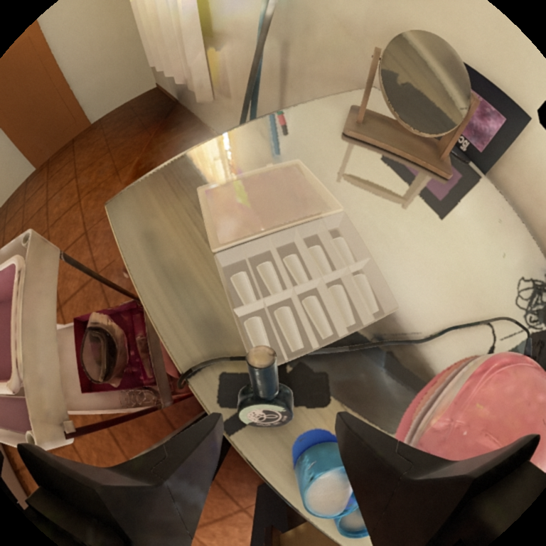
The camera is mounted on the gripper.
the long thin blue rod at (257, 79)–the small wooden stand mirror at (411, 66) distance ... 57.7 centimeters
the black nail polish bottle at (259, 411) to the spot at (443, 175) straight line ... 39.9 centimeters
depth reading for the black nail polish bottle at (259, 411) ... 15.7 centimeters
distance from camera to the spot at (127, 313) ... 45.0 centimeters
